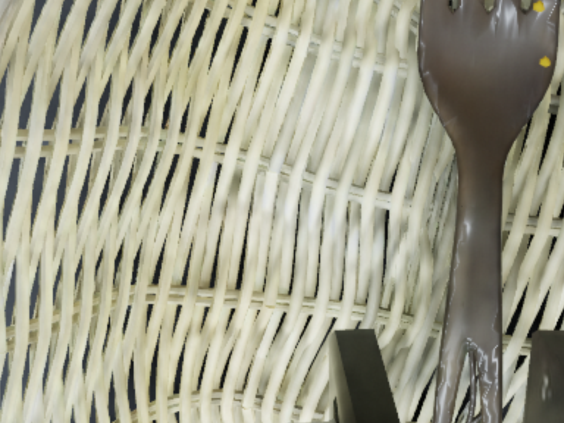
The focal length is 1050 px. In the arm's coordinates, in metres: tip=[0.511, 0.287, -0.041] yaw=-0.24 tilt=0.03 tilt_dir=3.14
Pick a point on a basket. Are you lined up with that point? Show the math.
Basket: at (344, 60)
Where the gripper would land: (419, 297)
Offset right in the image ≈ -0.015 m
Offset up in the image ≈ 0.045 m
Image right, in the arm's axes = (cos(yaw), sin(yaw)) = (cos(-0.24), sin(-0.24)) = (0.971, -0.238)
Image up, in the arm's axes = (-sin(yaw), cos(yaw)) = (0.238, 0.971)
Move = offset right · image right + offset up · image up = -0.015 · (0.971, -0.238) + 0.045 · (0.238, 0.971) = (-0.004, 0.047) m
New position = tip + move = (0.511, 0.287) + (-0.004, 0.047) = (0.507, 0.334) m
Length of the move = √((-0.004)² + 0.047²) = 0.047 m
Lined up (within 0.02 m)? 0.047 ≥ 0.02, so no
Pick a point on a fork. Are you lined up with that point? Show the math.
Fork: at (482, 80)
Where the gripper would land: (419, 297)
Offset right in the image ≈ 0.008 m
Offset up in the image ≈ 0.043 m
Image right, in the arm's axes = (cos(yaw), sin(yaw)) = (cos(-0.24), sin(-0.24)) = (0.971, -0.238)
Image up, in the arm's axes = (-sin(yaw), cos(yaw)) = (0.238, 0.971)
Move = offset right · image right + offset up · image up = 0.008 · (0.971, -0.238) + 0.043 · (0.238, 0.971) = (0.018, 0.040) m
New position = tip + move = (0.511, 0.287) + (0.018, 0.040) = (0.529, 0.327) m
Length of the move = √(0.018² + 0.040²) = 0.044 m
Lined up (within 0.02 m)? 0.044 ≥ 0.02, so no
